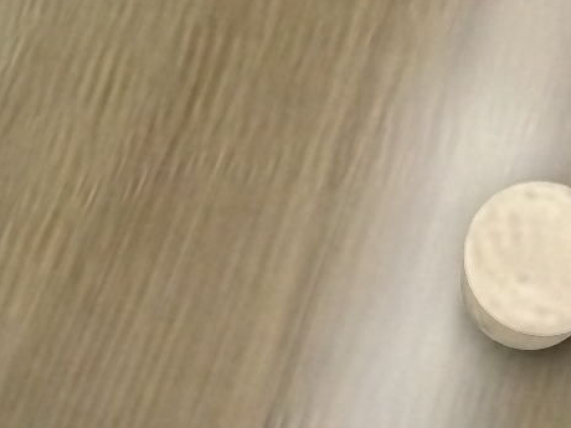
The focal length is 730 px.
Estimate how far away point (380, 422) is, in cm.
16.0
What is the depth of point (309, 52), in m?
0.18
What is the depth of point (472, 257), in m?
0.14
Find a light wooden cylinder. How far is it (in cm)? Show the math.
Pixel: (533, 261)
Edge pixels: (540, 181), (540, 348)
Apparent size = 348 - 181 = 167 px
Physical size ≈ 3.3 cm
Depth = focal length × physical size / apparent size = 730 × 3.3 / 167 = 14.4 cm
